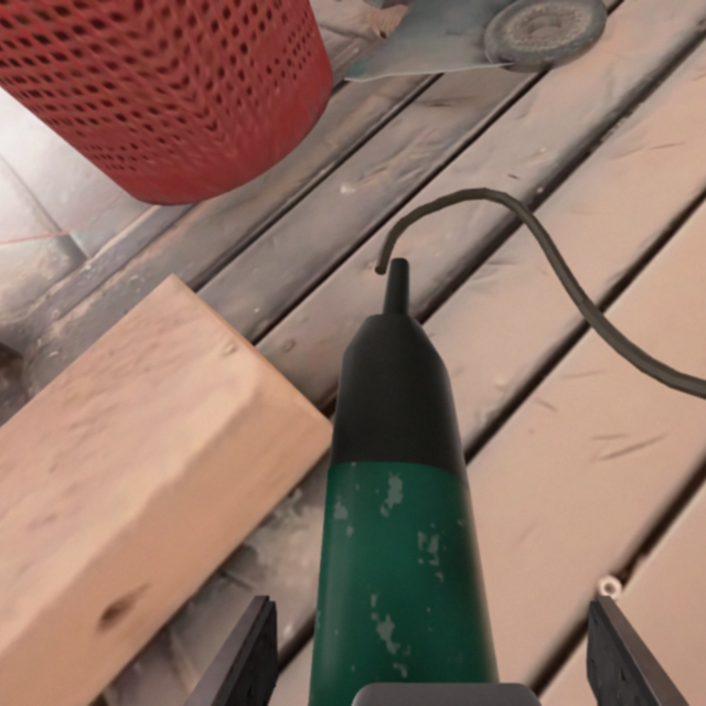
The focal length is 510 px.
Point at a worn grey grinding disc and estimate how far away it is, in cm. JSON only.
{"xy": [514, 29], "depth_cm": 36.2}
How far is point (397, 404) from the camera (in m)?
0.193
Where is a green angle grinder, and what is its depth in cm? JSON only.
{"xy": [404, 488], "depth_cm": 17.0}
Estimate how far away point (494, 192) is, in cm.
28.6
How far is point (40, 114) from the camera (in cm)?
32.1
